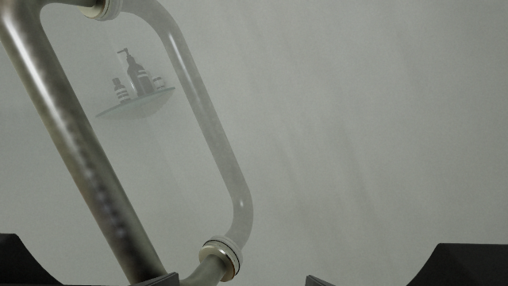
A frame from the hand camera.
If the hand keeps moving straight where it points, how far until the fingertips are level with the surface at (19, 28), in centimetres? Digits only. 2.4
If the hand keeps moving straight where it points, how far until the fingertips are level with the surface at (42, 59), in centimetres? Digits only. 2.3
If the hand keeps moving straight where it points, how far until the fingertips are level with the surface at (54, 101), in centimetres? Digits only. 1.6
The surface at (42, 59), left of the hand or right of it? left
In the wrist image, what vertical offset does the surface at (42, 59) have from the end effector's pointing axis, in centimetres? up 11.8
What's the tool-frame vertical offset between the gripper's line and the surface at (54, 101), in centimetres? up 9.9
